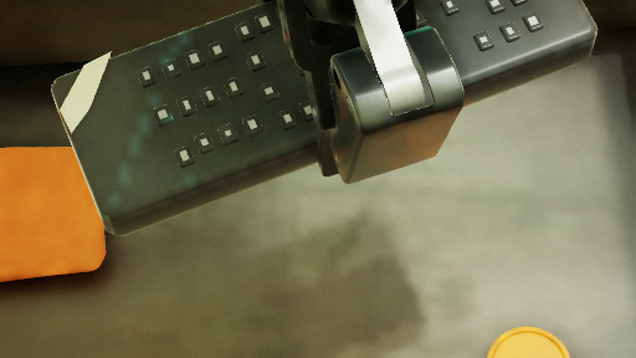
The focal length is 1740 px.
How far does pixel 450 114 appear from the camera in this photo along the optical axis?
1.405 ft

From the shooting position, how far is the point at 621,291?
0.664m

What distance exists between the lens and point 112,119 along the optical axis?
0.517 m

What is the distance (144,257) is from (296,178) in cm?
6.7

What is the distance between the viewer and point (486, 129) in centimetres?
69.5

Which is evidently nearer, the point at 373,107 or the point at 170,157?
the point at 373,107

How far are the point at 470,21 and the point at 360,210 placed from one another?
6.44 inches

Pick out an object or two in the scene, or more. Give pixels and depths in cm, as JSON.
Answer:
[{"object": "black remote", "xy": [205, 141], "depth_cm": 51.2}]

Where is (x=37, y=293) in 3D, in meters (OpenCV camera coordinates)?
(-0.107, 0.044, 0.663)

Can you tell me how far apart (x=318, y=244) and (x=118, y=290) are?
7.9 cm

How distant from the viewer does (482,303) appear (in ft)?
2.170

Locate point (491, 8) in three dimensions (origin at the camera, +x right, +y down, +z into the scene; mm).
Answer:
(53, -52, 531)

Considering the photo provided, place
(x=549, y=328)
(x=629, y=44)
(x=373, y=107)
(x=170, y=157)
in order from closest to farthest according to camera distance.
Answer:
(x=373, y=107) < (x=170, y=157) < (x=549, y=328) < (x=629, y=44)

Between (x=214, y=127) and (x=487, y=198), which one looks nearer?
(x=214, y=127)

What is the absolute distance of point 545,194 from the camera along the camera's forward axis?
2.238ft

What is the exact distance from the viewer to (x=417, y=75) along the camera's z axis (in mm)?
421

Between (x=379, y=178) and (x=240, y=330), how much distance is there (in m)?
0.083

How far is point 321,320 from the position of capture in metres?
0.659
